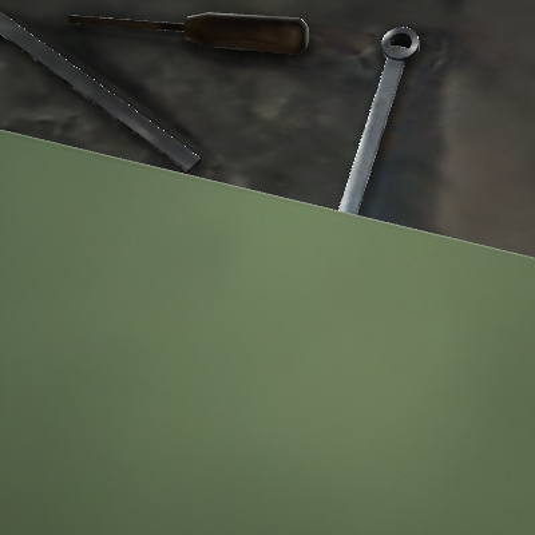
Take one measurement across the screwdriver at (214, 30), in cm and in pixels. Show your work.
Physical size ≈ 17.5 cm
Opposite edges: (68, 21), (308, 37)
Size in pixels = √((308 − 68)² + (37 − 21)²) = 241 px
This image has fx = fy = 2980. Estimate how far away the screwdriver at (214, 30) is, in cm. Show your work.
Depth = focal length × physical size / size in pixels = 2980 × 17.5 / 241 = 216.4 cm
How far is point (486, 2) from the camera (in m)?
2.068
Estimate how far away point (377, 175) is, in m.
2.002
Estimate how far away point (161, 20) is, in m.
2.088
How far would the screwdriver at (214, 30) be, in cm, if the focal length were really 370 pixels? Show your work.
Depth = focal length × physical size / size in pixels = 370 × 17.5 / 241 = 26.9 cm
